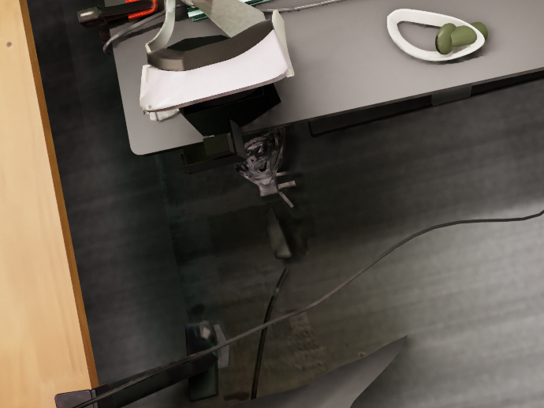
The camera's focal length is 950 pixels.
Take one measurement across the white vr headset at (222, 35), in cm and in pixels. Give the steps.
Physical size: about 17.7 cm
Opposite edges: (145, 46), (284, 27)
Size in the image = sqrt((284 - 145)^2 + (46 - 27)^2) = 140 px
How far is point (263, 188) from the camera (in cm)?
204.9
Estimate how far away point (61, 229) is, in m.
1.245
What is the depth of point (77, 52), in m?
2.205
